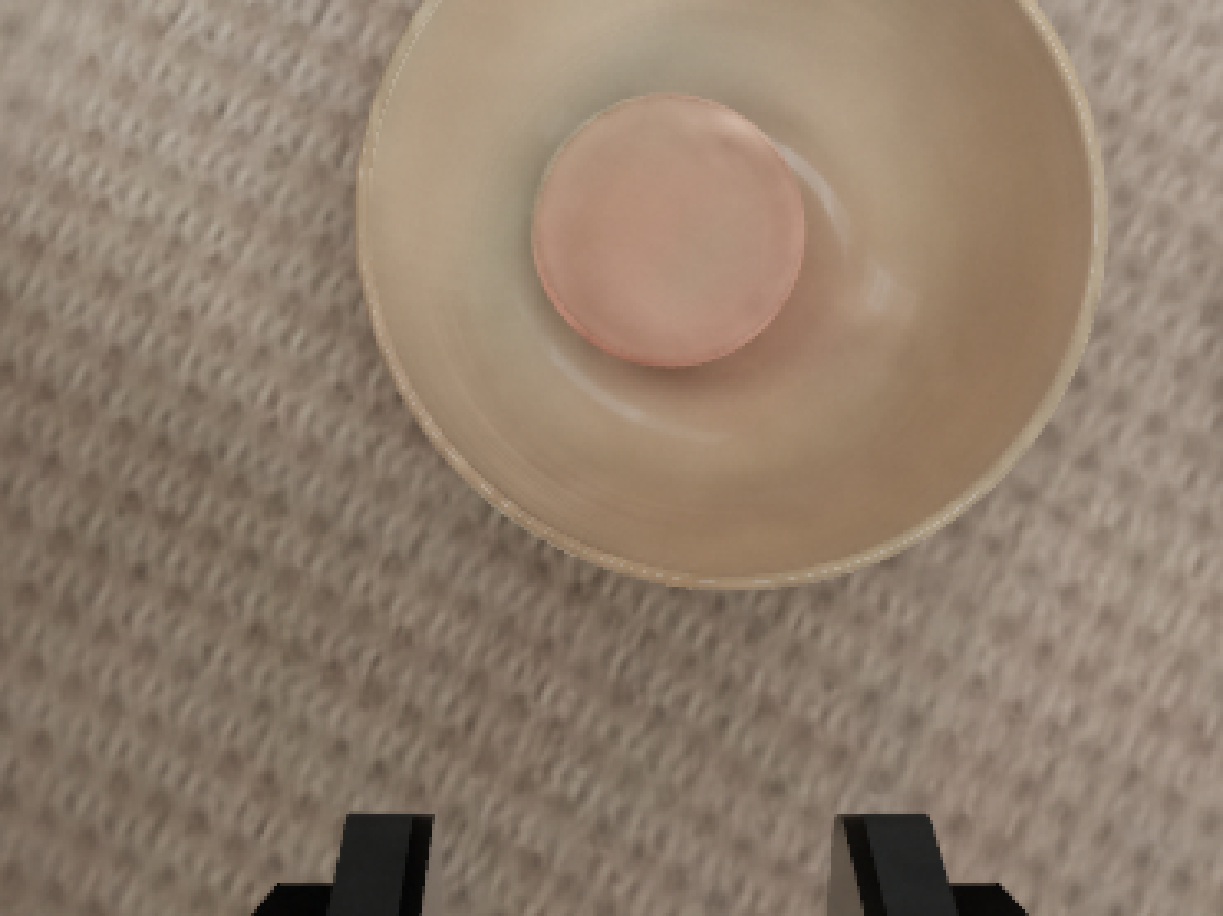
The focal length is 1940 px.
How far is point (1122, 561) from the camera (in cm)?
35.0
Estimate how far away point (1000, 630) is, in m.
0.349
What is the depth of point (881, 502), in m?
0.312
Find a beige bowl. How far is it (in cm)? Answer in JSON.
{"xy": [697, 486], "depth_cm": 33.5}
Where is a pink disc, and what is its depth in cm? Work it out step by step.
Pixel: (657, 215)
Edges: (530, 229), (804, 229)
Apparent size = 804 - 530 = 274 px
Actual size ≈ 4.9 cm
Depth = focal length · actual size / apparent size = 1940 · 4.9 / 274 = 34.7 cm
